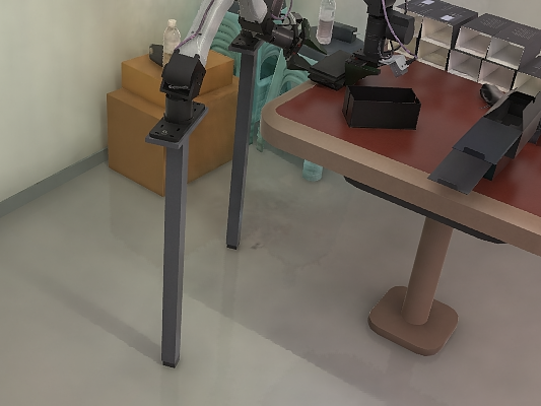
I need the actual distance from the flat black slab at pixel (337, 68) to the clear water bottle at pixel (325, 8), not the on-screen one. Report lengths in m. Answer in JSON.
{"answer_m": 0.92}
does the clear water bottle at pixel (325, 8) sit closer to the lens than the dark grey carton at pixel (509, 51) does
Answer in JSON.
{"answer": false}
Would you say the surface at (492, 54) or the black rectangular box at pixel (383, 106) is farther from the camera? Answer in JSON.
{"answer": "surface at (492, 54)"}
